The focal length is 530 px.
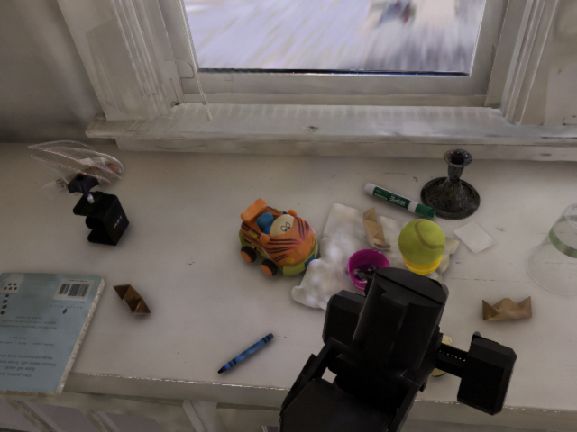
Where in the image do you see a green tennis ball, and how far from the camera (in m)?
(419, 237), 0.689 m

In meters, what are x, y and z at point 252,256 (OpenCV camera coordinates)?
(-0.052, 0.059, 0.778)

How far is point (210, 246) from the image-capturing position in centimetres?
82.6

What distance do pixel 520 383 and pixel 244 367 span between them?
0.343 m

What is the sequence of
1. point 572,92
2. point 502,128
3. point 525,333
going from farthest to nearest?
point 502,128
point 572,92
point 525,333

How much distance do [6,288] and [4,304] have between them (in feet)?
0.098

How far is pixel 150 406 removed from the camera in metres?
0.788

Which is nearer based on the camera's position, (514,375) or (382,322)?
(382,322)

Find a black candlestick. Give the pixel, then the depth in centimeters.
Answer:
[453,183], 81.5 centimeters

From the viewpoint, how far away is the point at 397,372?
38.6 cm

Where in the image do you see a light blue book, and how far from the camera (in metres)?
(27,334), 0.726 metres

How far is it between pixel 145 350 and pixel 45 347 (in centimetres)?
13.2

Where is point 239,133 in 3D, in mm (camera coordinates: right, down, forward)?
(-83, -140, 896)

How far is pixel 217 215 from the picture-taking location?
34.22 inches

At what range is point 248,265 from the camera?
795 mm

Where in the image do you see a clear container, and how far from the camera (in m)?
[566,269], 0.691 m

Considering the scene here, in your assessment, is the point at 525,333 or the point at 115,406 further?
the point at 115,406

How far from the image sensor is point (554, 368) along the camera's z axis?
64.4cm

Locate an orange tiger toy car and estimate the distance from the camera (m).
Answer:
(279,247), 0.743 m

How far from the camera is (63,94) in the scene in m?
0.943

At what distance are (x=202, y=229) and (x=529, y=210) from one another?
0.521m

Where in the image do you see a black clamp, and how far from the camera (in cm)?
(106, 232), 85.6 cm

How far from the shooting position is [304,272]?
0.777 meters
